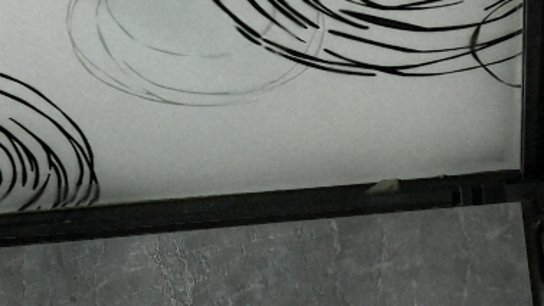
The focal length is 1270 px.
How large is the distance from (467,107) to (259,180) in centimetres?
20.7

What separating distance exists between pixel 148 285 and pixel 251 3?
0.264 meters

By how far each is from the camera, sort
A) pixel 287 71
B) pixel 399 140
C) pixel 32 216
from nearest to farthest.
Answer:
pixel 287 71
pixel 399 140
pixel 32 216

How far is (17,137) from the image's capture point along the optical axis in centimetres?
112.6

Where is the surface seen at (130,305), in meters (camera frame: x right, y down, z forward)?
(-0.121, 0.130, 1.076)

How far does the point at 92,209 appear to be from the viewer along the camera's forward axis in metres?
1.202

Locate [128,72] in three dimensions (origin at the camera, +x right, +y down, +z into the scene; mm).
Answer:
(-119, -67, 1058)

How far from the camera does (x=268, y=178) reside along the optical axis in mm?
1170

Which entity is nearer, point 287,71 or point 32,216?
point 287,71

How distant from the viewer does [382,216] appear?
3.584 feet

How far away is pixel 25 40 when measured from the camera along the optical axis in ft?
3.370

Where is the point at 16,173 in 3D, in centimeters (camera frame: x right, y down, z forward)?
(-23.5, 1.9, 116.7)

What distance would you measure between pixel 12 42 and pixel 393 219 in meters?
0.352

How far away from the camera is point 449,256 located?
1.059 metres

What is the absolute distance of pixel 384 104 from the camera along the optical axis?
1.086 metres

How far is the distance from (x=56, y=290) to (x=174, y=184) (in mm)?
156

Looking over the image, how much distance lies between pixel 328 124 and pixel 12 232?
1.027 ft

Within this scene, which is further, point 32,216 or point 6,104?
point 32,216

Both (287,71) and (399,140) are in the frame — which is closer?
(287,71)

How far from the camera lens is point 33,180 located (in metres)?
1.175

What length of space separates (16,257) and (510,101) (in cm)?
45.2

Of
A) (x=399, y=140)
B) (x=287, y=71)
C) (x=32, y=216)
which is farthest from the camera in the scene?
(x=32, y=216)

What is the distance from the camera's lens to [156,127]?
1114 mm
